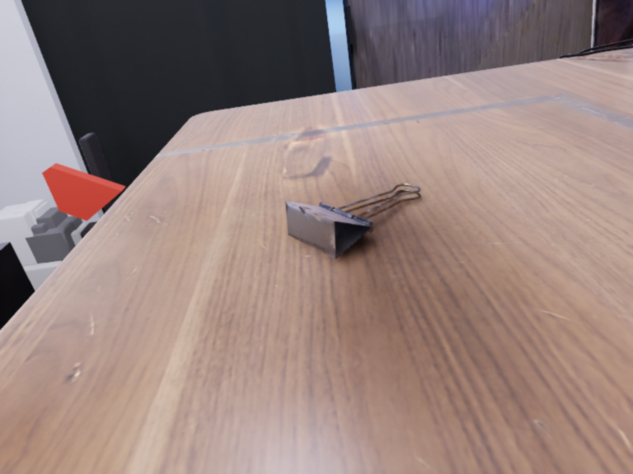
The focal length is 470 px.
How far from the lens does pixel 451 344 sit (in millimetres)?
202

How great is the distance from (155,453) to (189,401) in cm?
2.5

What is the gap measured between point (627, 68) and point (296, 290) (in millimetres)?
581

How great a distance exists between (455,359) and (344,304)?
64 mm

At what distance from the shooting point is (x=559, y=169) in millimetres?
348

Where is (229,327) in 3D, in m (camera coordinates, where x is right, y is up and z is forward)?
(-0.043, -0.045, 0.235)

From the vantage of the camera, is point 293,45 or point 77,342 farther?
point 293,45

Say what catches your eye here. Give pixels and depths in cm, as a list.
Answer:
- binder clip (318,225): 28.4 cm

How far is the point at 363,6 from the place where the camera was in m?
1.710

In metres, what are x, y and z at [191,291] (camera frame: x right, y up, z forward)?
(-0.072, -0.031, 0.271)

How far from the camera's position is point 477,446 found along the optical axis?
15.7 centimetres

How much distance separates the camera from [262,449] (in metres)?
0.168

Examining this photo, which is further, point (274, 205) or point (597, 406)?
point (274, 205)

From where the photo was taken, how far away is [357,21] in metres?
1.734

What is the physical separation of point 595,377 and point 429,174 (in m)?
0.226

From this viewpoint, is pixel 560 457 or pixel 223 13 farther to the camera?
pixel 223 13

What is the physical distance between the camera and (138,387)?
206mm

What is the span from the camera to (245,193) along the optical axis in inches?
15.66
